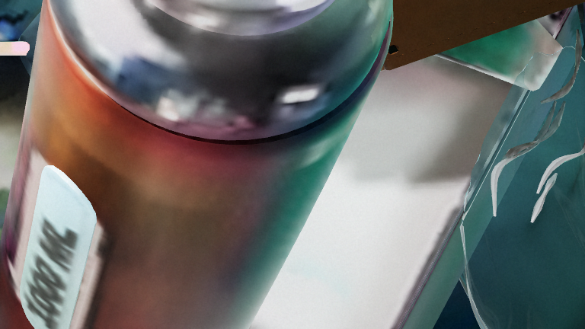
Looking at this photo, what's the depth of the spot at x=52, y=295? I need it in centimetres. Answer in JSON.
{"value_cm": 63.7}
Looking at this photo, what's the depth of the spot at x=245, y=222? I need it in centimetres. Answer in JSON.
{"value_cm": 57.1}
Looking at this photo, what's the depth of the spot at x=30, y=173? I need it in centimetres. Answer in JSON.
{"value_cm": 60.5}
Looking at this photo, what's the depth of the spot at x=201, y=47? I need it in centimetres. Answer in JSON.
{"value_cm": 50.9}
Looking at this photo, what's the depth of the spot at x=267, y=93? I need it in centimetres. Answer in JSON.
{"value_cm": 51.5}
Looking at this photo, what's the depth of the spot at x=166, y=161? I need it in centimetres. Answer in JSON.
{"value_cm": 53.6}
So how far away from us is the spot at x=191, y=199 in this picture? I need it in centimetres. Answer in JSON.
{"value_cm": 55.3}
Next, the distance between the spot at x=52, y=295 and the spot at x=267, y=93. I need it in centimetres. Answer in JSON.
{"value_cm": 14.7}
